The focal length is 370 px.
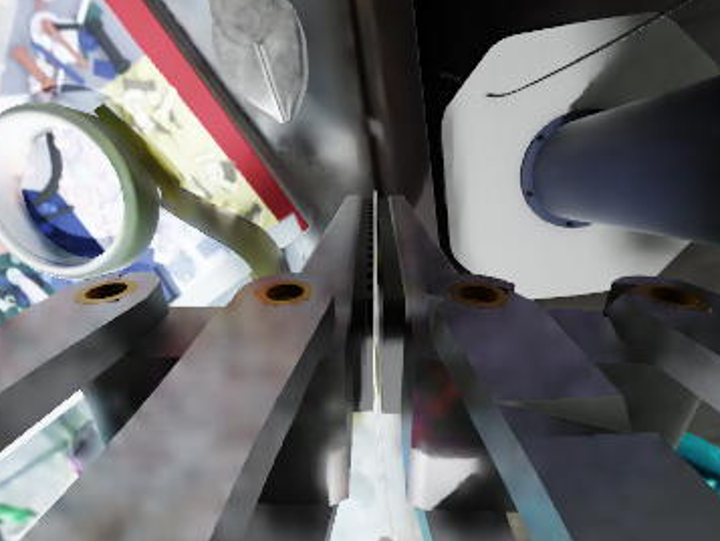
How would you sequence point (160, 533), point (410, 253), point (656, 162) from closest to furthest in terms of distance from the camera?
point (160, 533) < point (410, 253) < point (656, 162)

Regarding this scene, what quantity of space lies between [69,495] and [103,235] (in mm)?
132

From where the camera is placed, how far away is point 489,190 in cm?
73.3

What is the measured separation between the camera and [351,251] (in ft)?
0.213

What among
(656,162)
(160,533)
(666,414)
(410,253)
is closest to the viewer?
(160,533)

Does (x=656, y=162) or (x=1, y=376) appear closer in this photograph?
(x=1, y=376)

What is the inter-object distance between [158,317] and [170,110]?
0.100 metres

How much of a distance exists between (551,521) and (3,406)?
0.035 m

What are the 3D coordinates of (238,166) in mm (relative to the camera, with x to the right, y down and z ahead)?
(-39, -33, 120)

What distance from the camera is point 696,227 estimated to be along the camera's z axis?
37.9 centimetres

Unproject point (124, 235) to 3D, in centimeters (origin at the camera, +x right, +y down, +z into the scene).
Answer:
(-7.2, -1.0, 11.4)

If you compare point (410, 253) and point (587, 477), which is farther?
point (410, 253)

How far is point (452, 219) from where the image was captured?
2.451ft

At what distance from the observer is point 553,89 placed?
69.0 cm

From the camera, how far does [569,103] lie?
0.694 meters

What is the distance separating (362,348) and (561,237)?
2.639 ft

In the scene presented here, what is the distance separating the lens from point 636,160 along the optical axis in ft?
1.406

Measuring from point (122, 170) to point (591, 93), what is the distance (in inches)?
31.85

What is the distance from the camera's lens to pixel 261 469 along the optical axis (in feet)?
0.074

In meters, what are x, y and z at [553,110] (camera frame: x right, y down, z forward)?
(0.353, -0.289, 0.698)

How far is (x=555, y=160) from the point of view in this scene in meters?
0.620

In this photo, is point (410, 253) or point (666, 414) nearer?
point (666, 414)

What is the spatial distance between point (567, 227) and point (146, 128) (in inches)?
30.38
